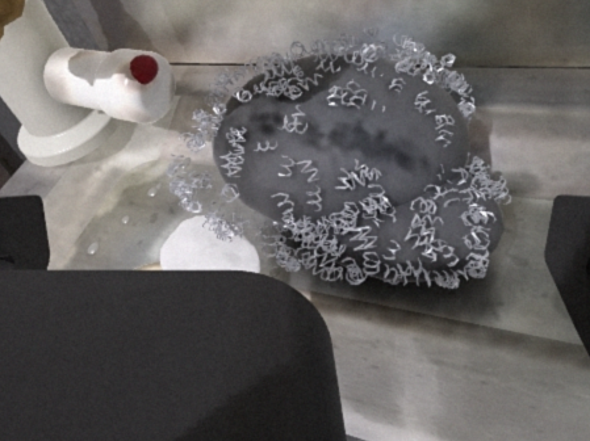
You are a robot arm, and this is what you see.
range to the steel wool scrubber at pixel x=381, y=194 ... 15.0 centimetres
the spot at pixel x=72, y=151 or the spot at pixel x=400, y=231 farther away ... the spot at pixel x=72, y=151
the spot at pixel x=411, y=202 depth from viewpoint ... 15.6 centimetres
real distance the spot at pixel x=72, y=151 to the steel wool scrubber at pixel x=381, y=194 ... 14.2 centimetres
